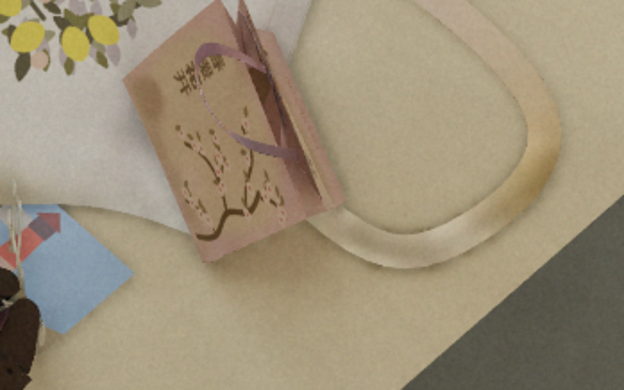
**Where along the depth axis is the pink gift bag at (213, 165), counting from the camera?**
Its depth is about 1.26 m.

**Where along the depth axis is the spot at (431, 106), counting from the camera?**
Its depth is about 1.38 m.

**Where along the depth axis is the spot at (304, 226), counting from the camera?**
Its depth is about 1.37 m.

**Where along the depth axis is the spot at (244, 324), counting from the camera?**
Its depth is about 1.37 m.

